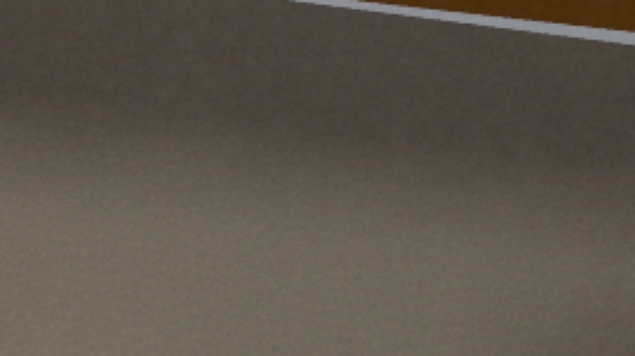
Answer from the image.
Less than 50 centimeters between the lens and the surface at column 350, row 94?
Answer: no
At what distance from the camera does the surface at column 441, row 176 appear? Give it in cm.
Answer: 108.2
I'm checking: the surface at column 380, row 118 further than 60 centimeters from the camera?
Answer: yes
